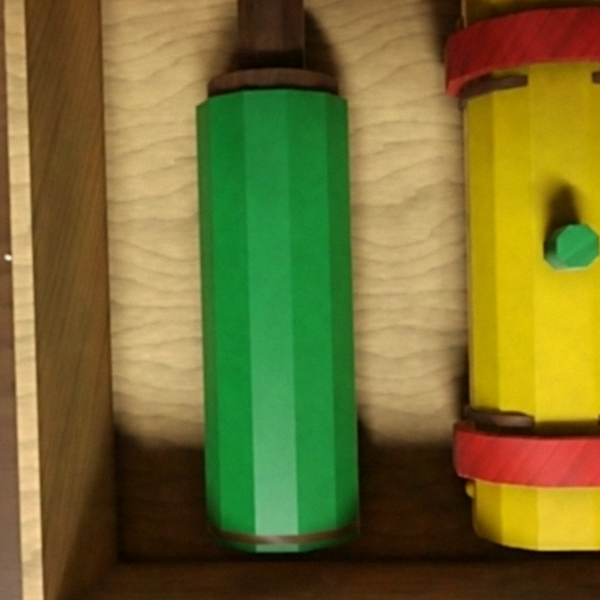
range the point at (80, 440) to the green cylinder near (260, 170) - 0.088 m.
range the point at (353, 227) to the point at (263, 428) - 0.073 m.
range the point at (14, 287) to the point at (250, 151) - 0.068 m.
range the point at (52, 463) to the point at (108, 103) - 0.116 m.
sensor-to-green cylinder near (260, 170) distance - 0.242 m.
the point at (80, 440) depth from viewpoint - 0.254 m.
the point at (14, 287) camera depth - 0.222 m.
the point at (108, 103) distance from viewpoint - 0.288 m.
